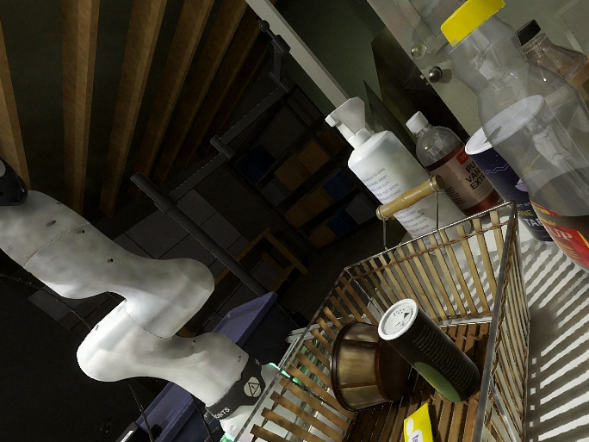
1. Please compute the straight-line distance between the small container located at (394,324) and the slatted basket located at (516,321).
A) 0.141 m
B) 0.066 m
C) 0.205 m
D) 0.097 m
D) 0.097 m
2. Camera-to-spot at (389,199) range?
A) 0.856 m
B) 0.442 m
B) 0.442 m
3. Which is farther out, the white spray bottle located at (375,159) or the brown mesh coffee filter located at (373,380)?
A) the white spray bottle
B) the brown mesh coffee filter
A) the white spray bottle
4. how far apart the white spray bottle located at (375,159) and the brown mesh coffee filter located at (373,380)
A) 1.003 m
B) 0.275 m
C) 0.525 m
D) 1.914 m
B) 0.275 m
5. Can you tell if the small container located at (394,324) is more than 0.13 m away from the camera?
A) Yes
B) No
A) Yes
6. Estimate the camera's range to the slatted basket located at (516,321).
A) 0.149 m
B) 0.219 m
B) 0.219 m
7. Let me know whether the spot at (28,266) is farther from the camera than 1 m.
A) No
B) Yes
A) No
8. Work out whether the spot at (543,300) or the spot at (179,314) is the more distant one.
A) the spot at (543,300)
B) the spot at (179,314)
B) the spot at (179,314)
